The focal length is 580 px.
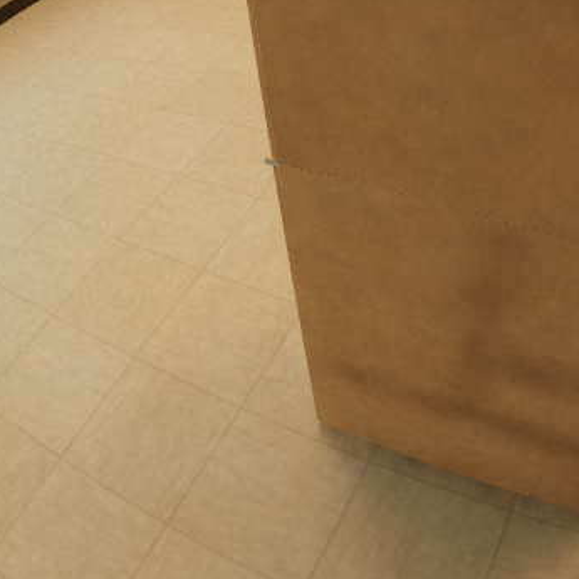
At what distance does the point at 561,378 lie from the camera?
2.321 ft

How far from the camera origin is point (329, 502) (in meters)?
1.076

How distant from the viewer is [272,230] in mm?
1565

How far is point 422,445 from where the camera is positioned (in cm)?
105.1

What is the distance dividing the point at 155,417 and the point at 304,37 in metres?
0.947

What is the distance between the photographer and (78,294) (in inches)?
58.93

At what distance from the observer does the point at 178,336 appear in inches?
54.10

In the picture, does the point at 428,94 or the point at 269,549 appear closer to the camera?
the point at 428,94

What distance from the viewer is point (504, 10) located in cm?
40.0

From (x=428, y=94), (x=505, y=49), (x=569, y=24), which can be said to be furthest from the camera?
(x=428, y=94)

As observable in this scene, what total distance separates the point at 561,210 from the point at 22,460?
1.201 meters

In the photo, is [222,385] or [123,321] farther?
[123,321]

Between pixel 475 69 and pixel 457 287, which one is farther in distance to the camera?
pixel 457 287

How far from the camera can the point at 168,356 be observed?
1.340 m

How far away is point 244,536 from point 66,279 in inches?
34.55

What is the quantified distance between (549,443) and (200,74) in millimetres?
1897

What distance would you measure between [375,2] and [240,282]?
105.3 cm

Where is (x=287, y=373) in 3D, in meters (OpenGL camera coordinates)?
(-0.004, -0.186, -1.276)

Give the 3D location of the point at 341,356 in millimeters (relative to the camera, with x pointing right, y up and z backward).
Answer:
(84, -110, -937)

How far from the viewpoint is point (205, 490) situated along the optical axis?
1.119 m

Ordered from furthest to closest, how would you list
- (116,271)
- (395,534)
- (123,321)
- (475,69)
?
(116,271) → (123,321) → (395,534) → (475,69)

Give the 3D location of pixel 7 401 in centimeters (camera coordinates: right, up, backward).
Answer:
(-69.3, -28.7, -129.7)

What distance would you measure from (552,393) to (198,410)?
0.761 metres
